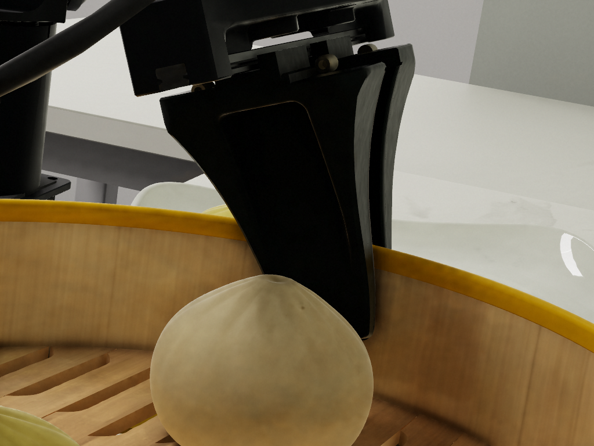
Between point (474, 275) and the steamed bun at pixel (253, 390), the one closer to the camera is the steamed bun at pixel (253, 390).
The steamed bun at pixel (253, 390) and point (474, 275) are 76 mm apart.
Point (50, 186) appears at a camera distance of 640 mm.
The depth of point (206, 397) is 279 mm.
Between point (554, 13) and point (61, 389), the one lying at greater depth is point (554, 13).
From the viewpoint of this photo, point (383, 303) is 341 mm away.
The vector from point (50, 186) to point (61, 389) has a length of 332 mm.
